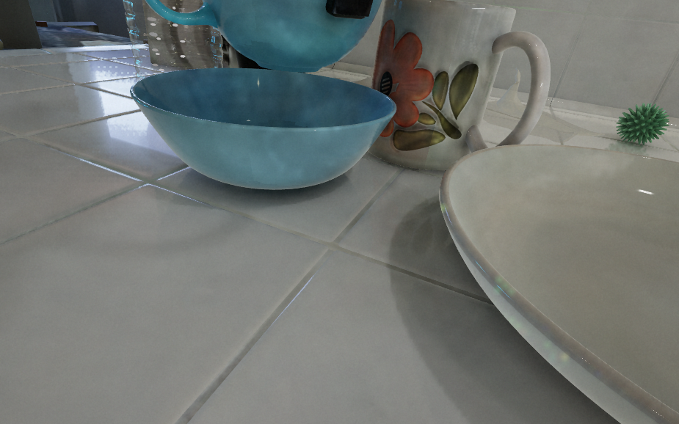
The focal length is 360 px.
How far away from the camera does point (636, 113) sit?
0.366m

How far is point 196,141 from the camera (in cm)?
15.8

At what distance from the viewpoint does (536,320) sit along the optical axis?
85 millimetres

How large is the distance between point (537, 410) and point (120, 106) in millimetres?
349

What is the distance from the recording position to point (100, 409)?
0.290ft

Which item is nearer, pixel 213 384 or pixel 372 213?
pixel 213 384

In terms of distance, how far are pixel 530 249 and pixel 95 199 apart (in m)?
0.204

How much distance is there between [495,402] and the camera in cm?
10.2

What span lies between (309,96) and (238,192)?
0.112 m

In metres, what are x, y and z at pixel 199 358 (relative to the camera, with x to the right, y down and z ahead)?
(-0.041, 0.042, 0.104)

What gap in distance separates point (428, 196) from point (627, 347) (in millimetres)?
119

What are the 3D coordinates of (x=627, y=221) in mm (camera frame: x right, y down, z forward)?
(155, 5, 197)

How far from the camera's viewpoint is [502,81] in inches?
20.70

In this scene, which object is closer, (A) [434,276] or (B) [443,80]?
(A) [434,276]

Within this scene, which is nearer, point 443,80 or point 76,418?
point 76,418

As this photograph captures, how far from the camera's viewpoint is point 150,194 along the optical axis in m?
0.183

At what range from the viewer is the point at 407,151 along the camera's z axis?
0.246 m
